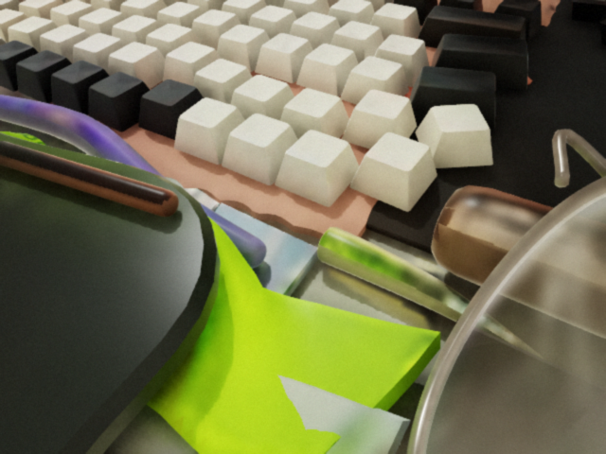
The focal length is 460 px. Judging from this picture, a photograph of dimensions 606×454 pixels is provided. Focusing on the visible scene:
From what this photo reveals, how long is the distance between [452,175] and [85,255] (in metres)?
0.093

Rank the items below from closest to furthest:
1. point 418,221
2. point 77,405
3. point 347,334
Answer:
1. point 77,405
2. point 347,334
3. point 418,221

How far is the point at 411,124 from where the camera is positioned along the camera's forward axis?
137mm

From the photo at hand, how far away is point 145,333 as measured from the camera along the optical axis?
0.071 metres

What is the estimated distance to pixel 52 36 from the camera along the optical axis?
173mm

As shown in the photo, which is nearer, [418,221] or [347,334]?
[347,334]

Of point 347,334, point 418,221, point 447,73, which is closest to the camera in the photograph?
point 347,334

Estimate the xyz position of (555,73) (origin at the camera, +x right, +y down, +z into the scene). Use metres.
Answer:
(0.089, -0.054, 0.162)

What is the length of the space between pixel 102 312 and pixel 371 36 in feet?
0.438

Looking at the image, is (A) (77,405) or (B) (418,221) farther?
(B) (418,221)

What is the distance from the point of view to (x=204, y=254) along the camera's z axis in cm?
8.2

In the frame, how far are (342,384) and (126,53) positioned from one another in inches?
5.44

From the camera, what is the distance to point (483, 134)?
12.2 centimetres

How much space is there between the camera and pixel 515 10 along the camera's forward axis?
17.4cm

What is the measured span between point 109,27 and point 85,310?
5.83 inches

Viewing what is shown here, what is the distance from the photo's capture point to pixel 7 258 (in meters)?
0.082

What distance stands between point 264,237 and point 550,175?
0.260 ft

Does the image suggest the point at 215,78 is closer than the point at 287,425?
No

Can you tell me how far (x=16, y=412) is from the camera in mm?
63

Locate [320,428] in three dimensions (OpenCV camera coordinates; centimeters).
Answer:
(0.3, 3.3, 7.5)

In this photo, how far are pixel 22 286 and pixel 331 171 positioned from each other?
7.0 centimetres

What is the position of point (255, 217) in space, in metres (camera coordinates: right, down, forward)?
(-0.013, -0.003, 0.121)

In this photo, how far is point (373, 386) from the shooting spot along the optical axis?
0.262 feet
